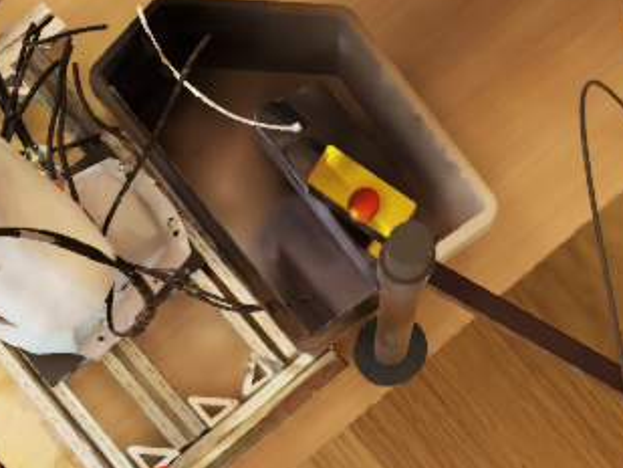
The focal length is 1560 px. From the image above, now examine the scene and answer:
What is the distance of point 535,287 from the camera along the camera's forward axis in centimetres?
246.1

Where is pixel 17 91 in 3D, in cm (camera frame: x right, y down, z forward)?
(-29.5, -14.3, 162.5)

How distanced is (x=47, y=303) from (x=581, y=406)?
1.33 metres

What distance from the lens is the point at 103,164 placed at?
1668mm

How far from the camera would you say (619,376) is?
47.90 inches

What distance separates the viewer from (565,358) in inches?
47.99

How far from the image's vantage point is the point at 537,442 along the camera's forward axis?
7.879ft

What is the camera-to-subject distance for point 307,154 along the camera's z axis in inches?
62.73

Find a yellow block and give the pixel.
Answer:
[325, 180]

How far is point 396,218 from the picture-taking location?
1.53 meters

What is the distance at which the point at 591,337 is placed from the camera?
2.44 m

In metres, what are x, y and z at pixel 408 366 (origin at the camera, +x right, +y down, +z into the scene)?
(0.102, 0.139, 1.647)
